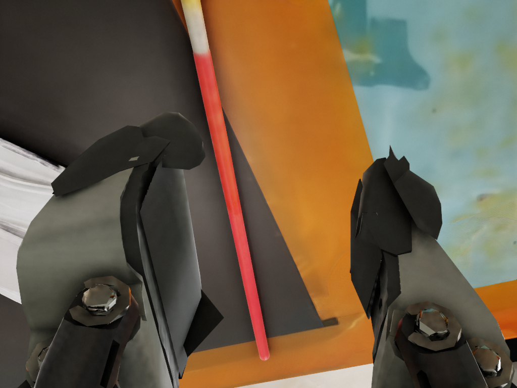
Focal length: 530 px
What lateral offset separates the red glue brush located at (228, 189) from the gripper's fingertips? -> 0.019 m left.
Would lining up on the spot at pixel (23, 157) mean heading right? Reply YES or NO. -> NO.
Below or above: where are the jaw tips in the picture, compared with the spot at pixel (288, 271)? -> Above.
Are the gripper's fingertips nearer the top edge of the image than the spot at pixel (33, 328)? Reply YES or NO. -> YES.
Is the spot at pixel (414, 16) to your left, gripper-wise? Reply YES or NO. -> NO.
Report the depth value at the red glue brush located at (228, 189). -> 0.231 m.
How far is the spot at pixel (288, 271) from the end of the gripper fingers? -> 0.151 m.
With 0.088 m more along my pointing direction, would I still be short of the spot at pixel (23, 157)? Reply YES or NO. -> NO.
